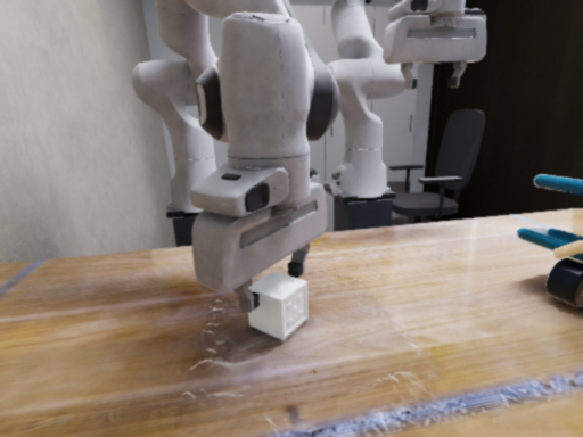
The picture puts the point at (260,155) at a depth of 31.2 centimetres.
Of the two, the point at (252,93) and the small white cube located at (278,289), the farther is the small white cube located at (278,289).
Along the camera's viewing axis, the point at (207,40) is 77.5 centimetres out.
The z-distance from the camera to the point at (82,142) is 136.9 centimetres.
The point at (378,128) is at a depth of 95.1 centimetres.
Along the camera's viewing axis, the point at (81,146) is 135.5 centimetres out.
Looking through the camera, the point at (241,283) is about 32.7 centimetres away.
